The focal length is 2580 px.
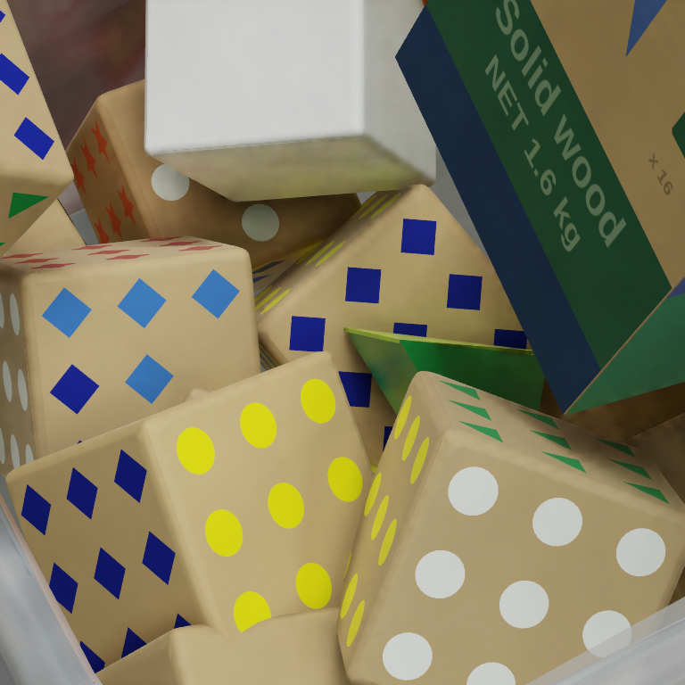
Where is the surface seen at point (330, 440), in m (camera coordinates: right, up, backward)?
(-0.003, -0.021, -0.547)

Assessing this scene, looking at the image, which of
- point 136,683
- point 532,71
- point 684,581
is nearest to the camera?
point 532,71

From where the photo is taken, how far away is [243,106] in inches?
23.49

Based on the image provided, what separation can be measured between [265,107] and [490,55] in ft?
0.338

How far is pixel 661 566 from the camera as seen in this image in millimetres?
502

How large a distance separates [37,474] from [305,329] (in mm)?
96

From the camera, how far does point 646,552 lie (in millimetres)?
501

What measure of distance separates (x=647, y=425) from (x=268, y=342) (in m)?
0.097

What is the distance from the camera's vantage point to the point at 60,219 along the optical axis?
651mm

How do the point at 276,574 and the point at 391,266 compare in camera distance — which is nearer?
the point at 276,574

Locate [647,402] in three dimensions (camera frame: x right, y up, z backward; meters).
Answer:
(0.075, -0.015, -0.639)

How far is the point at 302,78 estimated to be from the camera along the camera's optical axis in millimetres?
592

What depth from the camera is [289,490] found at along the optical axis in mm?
536

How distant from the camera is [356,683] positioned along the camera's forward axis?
503mm

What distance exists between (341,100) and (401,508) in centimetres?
12.0

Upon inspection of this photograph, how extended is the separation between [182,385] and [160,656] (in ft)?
0.336

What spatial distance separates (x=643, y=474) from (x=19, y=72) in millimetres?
166

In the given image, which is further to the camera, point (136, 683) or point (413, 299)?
point (413, 299)

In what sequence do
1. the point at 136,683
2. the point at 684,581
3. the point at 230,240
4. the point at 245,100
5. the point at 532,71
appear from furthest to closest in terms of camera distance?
the point at 230,240 → the point at 245,100 → the point at 684,581 → the point at 136,683 → the point at 532,71

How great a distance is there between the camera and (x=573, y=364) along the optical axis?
0.502 m

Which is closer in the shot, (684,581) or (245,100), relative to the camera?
(684,581)

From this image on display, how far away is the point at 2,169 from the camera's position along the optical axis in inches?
21.70

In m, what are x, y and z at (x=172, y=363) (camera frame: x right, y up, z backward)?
(-0.040, -0.005, -0.602)
